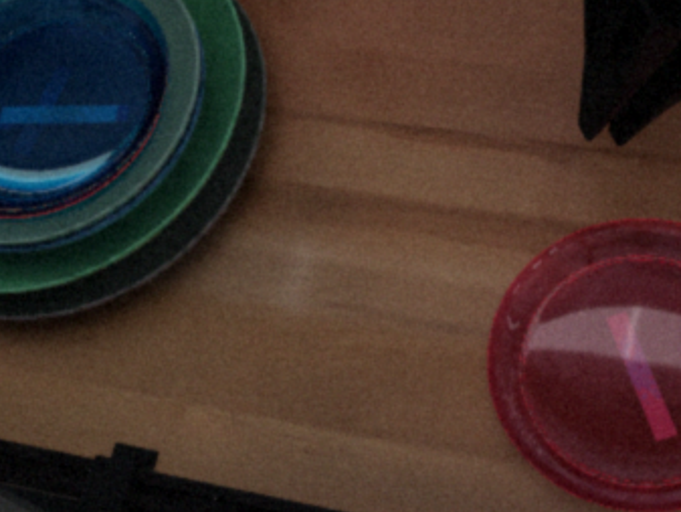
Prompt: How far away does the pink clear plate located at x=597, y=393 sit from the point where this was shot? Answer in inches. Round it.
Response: 25 inches

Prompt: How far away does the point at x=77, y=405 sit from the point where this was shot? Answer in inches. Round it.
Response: 27 inches

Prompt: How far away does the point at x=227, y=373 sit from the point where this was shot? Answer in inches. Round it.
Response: 27 inches

